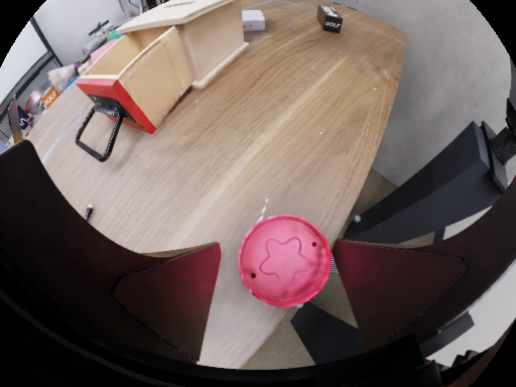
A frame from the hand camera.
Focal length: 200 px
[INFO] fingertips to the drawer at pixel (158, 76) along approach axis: 139 mm
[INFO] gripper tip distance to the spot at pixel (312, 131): 144 mm
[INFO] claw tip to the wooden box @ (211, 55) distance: 265 mm
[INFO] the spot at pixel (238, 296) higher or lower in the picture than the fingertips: lower
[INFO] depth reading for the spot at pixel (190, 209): 175 mm
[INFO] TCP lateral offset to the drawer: left: 125 mm
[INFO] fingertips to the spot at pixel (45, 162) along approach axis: 129 mm
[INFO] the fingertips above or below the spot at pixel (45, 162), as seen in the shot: below
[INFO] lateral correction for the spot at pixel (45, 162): left
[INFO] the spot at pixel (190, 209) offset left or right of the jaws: left: 75 mm
